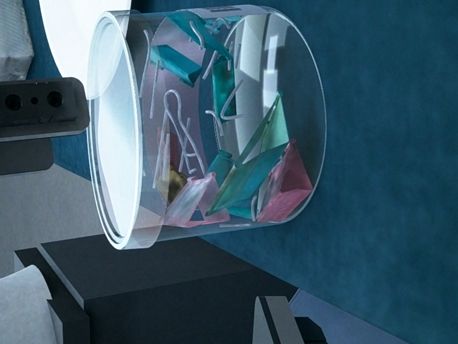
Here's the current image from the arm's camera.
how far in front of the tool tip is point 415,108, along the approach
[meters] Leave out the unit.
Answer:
0.08
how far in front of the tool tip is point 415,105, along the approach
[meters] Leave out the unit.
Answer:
0.08
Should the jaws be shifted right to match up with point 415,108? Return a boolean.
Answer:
true
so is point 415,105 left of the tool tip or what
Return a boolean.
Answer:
false
